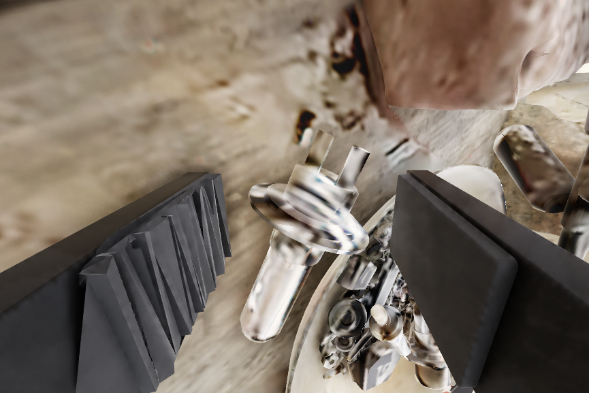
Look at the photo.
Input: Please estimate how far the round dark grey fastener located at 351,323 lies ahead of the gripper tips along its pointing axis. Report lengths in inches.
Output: Approx. 0.8 inches.
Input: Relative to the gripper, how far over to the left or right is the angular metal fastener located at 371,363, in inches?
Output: Right 1.2 inches.
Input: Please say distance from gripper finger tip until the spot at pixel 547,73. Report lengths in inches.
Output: Approx. 3.3 inches.
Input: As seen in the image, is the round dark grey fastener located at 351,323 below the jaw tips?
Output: Yes.
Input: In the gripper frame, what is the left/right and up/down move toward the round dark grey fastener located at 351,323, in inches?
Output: Right 0.7 inches, then down 2.7 inches.
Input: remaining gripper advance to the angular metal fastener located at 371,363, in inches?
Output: Approx. 0.9 inches.
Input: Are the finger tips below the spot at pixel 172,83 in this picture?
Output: Yes.
